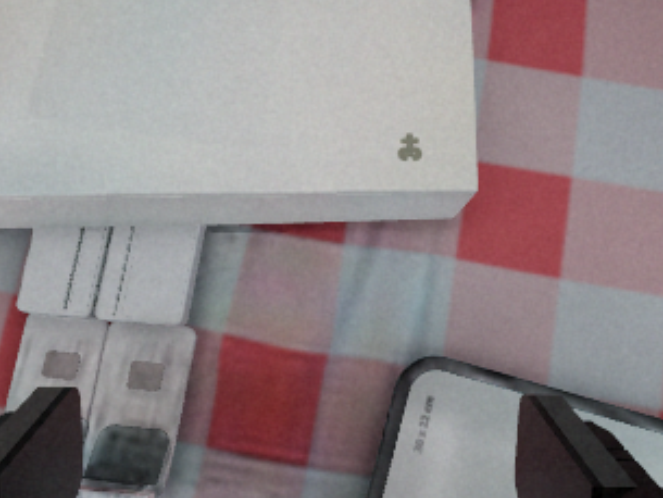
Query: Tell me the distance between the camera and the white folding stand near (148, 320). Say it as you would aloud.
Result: Ten inches.
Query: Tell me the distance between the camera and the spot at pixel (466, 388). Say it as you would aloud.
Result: Eleven inches.
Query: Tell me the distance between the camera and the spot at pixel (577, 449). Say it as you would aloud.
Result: Five inches.
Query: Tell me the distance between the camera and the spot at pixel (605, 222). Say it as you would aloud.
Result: Eleven inches.
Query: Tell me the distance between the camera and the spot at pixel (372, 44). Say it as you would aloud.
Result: Nine inches.
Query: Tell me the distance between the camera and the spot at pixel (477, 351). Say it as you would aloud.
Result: Eleven inches.
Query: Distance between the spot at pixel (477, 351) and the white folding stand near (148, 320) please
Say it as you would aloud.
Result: Five inches.
